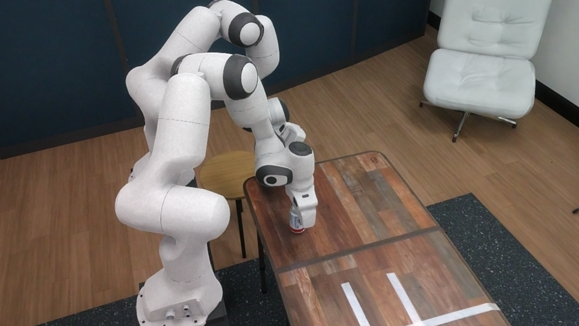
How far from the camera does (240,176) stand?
2.18 m

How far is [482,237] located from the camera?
242.5 cm

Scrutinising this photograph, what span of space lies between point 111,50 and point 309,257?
2.08m

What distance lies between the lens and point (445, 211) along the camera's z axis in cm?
257.2

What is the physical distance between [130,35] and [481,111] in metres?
2.22

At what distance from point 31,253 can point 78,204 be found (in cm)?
37.8

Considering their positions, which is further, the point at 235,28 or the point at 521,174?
the point at 521,174

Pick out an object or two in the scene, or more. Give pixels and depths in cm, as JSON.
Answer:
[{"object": "chair", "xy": [479, 76], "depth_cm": 287.5}]

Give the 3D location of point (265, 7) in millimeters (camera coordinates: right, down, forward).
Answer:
(-163, -1054, 3090)

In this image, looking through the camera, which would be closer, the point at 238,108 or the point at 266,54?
the point at 238,108

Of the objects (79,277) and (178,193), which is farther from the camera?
(79,277)

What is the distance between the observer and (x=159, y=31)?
290.7cm

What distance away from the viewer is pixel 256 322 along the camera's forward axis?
81.75 inches

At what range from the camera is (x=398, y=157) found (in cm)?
295.3

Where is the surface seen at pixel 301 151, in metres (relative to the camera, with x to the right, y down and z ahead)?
(0.035, -0.032, 1.319)

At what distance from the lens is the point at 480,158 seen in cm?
292.9

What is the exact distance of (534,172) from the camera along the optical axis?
282.2 centimetres

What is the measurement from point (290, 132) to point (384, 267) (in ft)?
1.81
